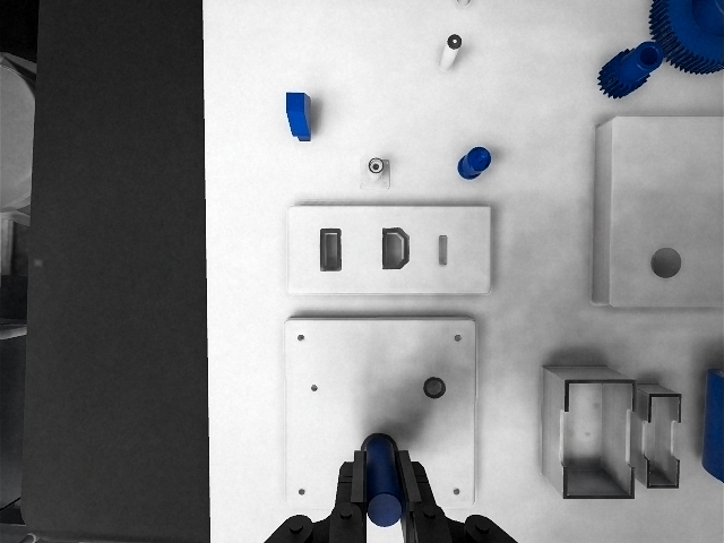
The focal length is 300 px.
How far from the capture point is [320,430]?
171 mm

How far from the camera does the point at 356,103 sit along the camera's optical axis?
175 millimetres

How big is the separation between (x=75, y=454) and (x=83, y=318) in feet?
0.284

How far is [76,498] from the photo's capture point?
0.616 ft

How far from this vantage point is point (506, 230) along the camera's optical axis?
177 mm

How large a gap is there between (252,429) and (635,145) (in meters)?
0.273

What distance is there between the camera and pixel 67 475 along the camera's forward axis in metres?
0.187

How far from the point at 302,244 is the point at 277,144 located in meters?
0.063

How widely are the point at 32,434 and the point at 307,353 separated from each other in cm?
18.6

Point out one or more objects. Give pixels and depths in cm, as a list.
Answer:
- blue block (296, 105): 14.9 cm
- small blue gear (630, 77): 16.2 cm
- small blue cylindrical connector (473, 167): 16.1 cm

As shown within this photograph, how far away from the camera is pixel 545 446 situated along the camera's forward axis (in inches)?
6.93

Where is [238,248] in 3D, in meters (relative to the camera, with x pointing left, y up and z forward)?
(0.074, 0.014, 0.177)

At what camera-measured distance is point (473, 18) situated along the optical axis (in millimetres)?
174

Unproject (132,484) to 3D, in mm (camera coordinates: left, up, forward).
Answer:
(145, -135, 188)

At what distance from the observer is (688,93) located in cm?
17.5
